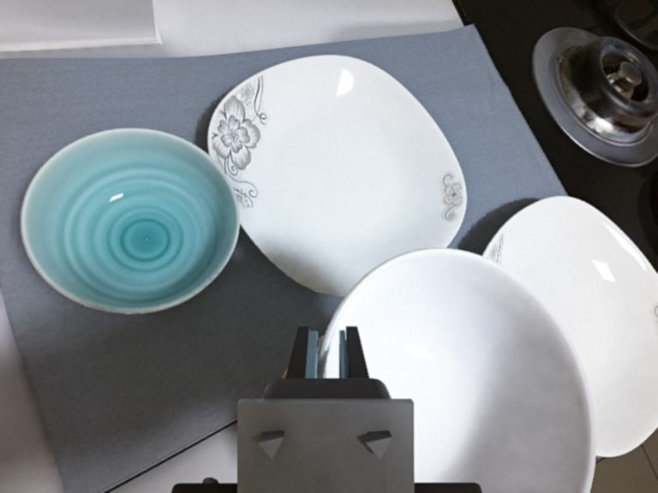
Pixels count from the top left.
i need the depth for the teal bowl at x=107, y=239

~0.281 m

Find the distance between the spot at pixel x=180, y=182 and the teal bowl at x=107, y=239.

~0.063 m

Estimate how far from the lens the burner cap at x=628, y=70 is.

~0.480 m

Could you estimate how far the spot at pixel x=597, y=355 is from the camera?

~0.380 m

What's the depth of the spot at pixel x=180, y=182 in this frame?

~0.297 m

